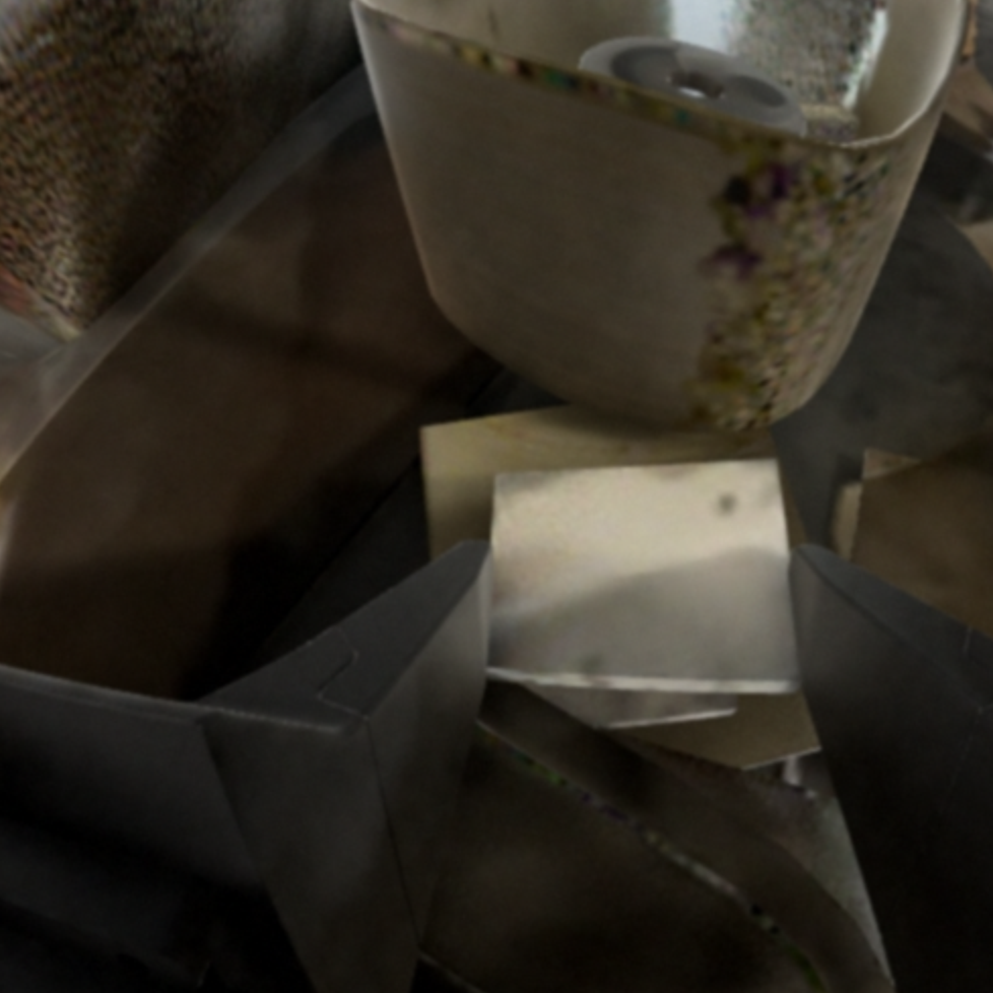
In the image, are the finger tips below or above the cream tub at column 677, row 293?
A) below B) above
A
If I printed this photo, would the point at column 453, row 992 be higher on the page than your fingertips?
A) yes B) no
B
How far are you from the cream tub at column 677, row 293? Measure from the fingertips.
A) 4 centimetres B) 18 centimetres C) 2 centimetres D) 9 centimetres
A
